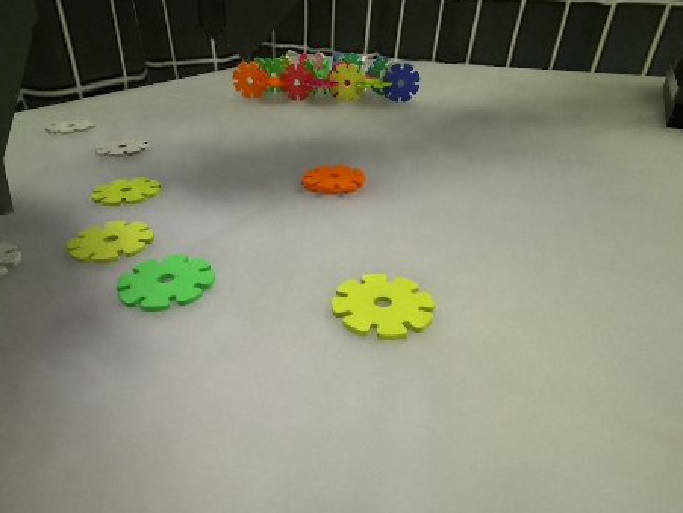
Subtracting the depth of the white snowflake block at pixel (x=124, y=149) from that of the multicolour toy assembly at pixel (x=382, y=79) gives 11.9 cm.
Subtracting the depth of pixel (x=161, y=512) from that of the green snowflake block at pixel (x=147, y=282) gives 6.4 cm.
Subtracting the depth of the yellow snowflake block at pixel (x=81, y=251) from that of the yellow-green snowflake block at pixel (x=121, y=191) gives 5.1 cm.
Subtracting the depth of pixel (x=641, y=194) from that of pixel (x=485, y=38) gives 38.4 cm.
Subtracting the depth of pixel (x=441, y=433) from that of pixel (x=146, y=168) gives 15.0 cm.
Subtracting the depth of pixel (x=636, y=158) from that of pixel (x=497, y=44) gives 33.3 cm.
